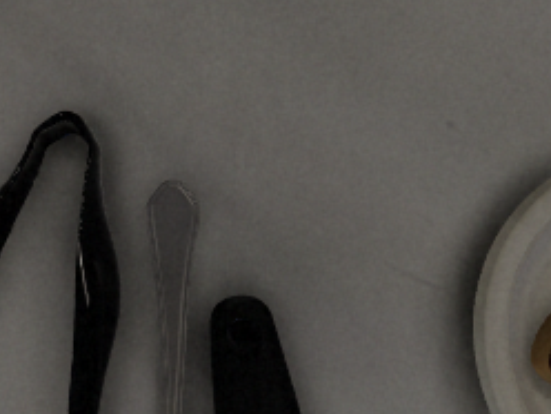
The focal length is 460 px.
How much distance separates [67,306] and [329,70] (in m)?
0.154

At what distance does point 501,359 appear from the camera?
19.7cm

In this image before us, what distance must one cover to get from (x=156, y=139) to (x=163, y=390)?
0.105 meters

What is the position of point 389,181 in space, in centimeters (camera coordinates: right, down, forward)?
(4.5, -1.1, 21.5)

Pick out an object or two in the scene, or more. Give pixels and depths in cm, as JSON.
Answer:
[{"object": "silver fork", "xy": [167, 228], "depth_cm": 18.6}]

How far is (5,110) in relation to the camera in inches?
6.98

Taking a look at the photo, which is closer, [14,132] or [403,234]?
[14,132]

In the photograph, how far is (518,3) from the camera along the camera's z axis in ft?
0.794

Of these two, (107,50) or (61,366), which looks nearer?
(61,366)

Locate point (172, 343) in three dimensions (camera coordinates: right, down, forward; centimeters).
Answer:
(-4.2, 5.5, 17.8)

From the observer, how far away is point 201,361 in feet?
0.607

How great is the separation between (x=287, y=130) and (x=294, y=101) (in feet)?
0.045

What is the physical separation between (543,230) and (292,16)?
134 mm

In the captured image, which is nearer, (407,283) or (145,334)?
(145,334)

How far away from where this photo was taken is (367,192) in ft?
0.696

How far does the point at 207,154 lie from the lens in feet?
0.647

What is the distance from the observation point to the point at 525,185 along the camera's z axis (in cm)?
23.0

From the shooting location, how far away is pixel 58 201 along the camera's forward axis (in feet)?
0.585
